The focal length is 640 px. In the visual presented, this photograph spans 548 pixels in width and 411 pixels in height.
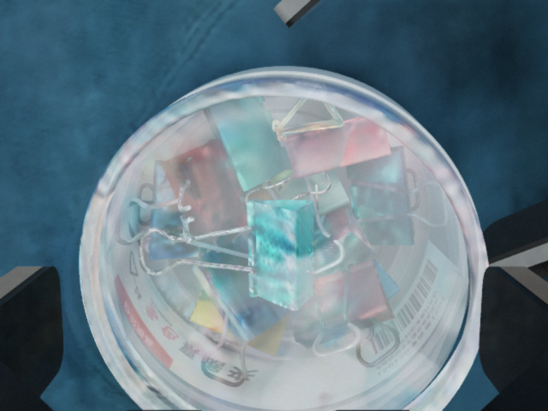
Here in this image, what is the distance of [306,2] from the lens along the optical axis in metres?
0.17

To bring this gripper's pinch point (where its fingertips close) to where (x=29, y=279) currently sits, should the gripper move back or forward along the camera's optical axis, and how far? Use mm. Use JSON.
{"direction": "back", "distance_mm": 20}

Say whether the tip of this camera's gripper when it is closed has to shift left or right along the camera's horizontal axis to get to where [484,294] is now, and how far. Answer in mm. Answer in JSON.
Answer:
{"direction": "right", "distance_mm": 43}

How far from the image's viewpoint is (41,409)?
0.185 feet

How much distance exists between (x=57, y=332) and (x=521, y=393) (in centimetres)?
9.6

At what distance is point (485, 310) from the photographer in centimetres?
12.8

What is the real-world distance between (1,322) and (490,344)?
0.291ft

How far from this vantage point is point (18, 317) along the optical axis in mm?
109

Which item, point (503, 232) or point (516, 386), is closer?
point (516, 386)

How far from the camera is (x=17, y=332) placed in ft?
0.36

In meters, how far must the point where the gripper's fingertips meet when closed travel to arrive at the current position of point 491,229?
0.09

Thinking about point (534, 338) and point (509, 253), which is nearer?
point (534, 338)

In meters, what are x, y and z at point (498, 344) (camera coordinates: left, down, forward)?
(-0.042, 0.026, 0.120)

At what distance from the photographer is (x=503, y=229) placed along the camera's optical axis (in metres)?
0.19

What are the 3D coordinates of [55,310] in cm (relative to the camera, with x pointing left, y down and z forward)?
(4.3, 2.1, 12.7)

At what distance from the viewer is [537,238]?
17.4 cm

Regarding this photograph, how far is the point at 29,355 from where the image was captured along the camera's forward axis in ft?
0.37

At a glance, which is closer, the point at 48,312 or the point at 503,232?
the point at 48,312

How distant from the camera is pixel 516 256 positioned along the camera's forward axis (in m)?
0.18

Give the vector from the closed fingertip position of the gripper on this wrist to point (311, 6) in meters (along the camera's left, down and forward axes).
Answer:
(-0.010, -0.072, 0.030)

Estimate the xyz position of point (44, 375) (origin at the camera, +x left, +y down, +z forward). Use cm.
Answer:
(4.3, 3.2, 12.1)

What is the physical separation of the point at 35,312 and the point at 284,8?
0.10 metres

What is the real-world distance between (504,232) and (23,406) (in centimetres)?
16.1

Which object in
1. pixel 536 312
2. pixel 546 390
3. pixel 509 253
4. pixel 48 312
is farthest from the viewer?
pixel 509 253

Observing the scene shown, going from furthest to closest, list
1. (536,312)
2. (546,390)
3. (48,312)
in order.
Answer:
(48,312) > (536,312) > (546,390)
